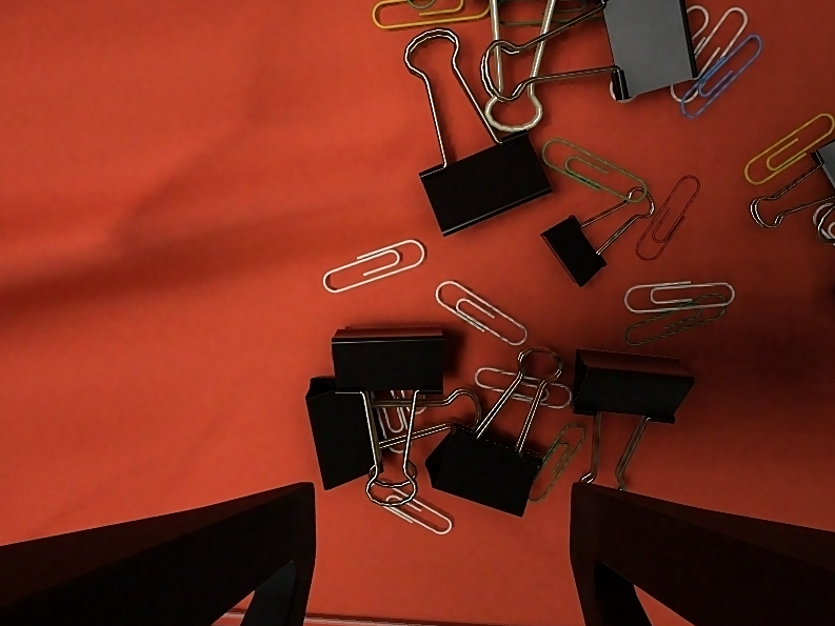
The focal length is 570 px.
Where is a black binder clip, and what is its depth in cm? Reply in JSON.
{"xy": [421, 354], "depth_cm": 16.1}
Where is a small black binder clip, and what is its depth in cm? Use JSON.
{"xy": [569, 248], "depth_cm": 16.2}
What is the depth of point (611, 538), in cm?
7.9
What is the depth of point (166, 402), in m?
0.180
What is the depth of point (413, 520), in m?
0.190
